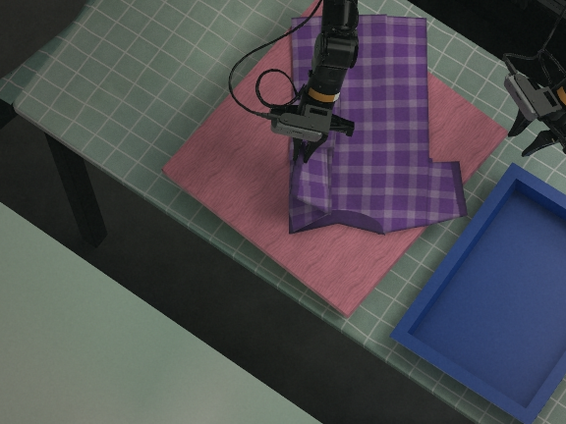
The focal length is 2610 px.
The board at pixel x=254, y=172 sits 14.9 ft from the camera.
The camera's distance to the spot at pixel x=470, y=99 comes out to 15.3 ft.
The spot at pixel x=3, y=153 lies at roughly 18.0 ft from the camera.
